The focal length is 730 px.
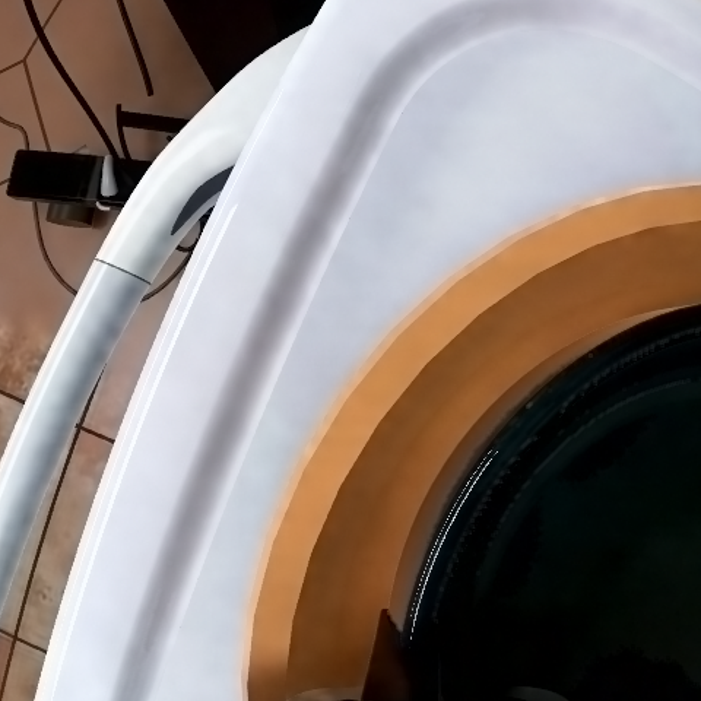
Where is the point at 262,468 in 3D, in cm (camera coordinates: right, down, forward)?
(-1.9, 2.5, 15.7)

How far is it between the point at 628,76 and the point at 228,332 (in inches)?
4.53

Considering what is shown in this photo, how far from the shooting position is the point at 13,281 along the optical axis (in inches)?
40.66

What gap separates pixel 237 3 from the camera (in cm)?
53.2

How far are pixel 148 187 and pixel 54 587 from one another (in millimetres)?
973

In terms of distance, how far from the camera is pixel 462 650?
0.336 feet

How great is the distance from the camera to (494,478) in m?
0.103

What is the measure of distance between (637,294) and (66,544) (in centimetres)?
105.5

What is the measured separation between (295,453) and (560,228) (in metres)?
0.078

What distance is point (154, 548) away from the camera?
14.8cm

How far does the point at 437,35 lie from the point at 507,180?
0.038 meters

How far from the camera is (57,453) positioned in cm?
22.9

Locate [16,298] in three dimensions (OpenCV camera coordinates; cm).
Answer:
(-50.5, -9.1, 103.2)

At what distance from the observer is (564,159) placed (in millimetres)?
164

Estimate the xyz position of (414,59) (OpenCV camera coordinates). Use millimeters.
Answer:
(13, -68, 160)

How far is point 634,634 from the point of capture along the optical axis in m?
0.130

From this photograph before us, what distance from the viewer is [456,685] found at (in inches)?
3.59
